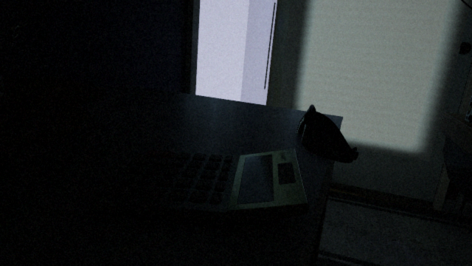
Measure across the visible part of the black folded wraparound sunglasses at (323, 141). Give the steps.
True size ≈ 4.0 cm
Edges: (312, 153), (338, 127)
Size in pixels = sqrt((338 - 312)^2 + (153 - 127)^2) = 37 px
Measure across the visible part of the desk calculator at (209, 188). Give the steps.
True size ≈ 13.9 cm
Edges: (98, 190), (305, 188)
Size in pixels = sqrt((305 - 98)^2 + (190 - 188)^2) = 207 px
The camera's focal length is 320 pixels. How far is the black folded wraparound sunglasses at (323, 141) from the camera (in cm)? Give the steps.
Depth = focal length * true size / size in pixels = 320 * 4.0 / 37 = 34.6 cm
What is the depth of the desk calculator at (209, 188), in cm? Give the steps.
Depth = focal length * true size / size in pixels = 320 * 13.9 / 207 = 21.5 cm
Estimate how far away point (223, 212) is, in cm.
19.9
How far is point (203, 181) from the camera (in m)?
0.232
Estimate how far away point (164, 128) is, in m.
0.407
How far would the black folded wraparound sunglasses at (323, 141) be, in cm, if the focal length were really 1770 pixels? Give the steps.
Depth = focal length * true size / size in pixels = 1770 * 4.0 / 37 = 191.4 cm
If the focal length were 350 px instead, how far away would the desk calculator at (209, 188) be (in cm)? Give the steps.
Depth = focal length * true size / size in pixels = 350 * 13.9 / 207 = 23.5 cm
